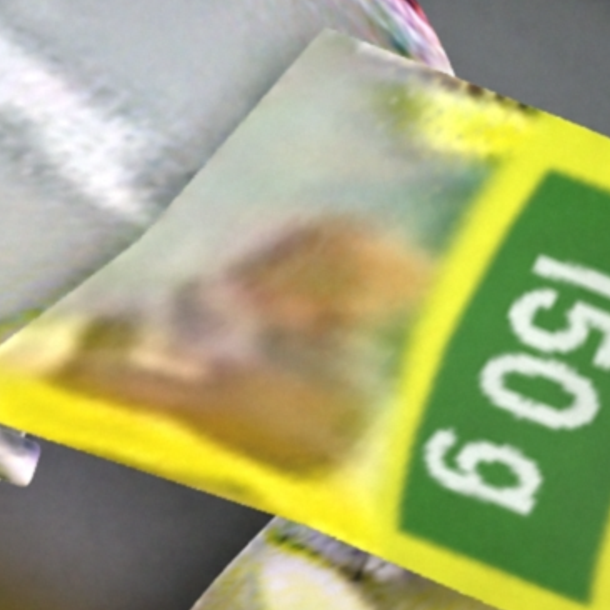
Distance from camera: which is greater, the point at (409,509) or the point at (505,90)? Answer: That's the point at (505,90).
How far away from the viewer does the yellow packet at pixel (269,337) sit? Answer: That's 25.9 in.
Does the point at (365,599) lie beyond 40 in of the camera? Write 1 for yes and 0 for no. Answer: 0
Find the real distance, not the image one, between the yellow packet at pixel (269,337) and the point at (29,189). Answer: I'd say 2.4 in.
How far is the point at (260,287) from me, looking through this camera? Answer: Its depth is about 25.9 in.
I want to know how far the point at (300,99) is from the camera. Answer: The depth is 26.2 in.
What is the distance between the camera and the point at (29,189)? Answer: Approximately 26.0 in.
